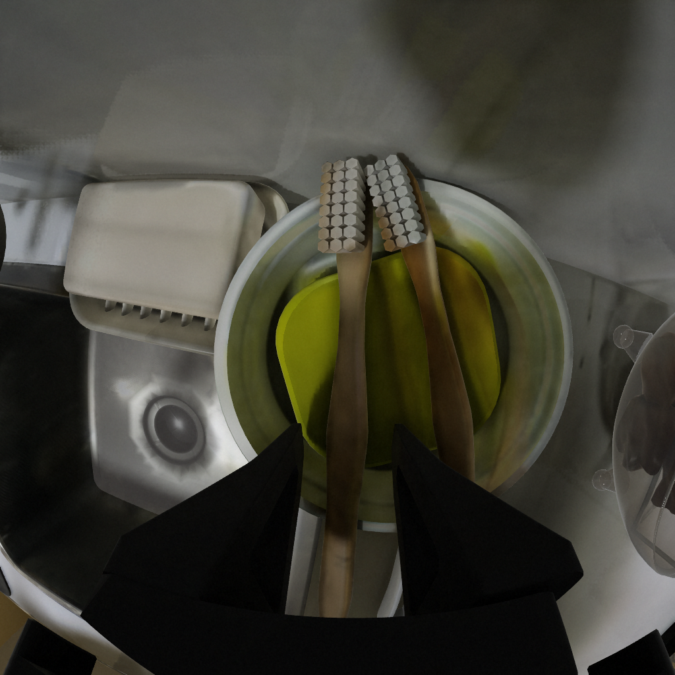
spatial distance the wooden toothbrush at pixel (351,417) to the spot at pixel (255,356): 0.05 m
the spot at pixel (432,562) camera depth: 0.08 m
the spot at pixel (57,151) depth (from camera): 0.09 m
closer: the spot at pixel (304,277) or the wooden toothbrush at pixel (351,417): the wooden toothbrush at pixel (351,417)
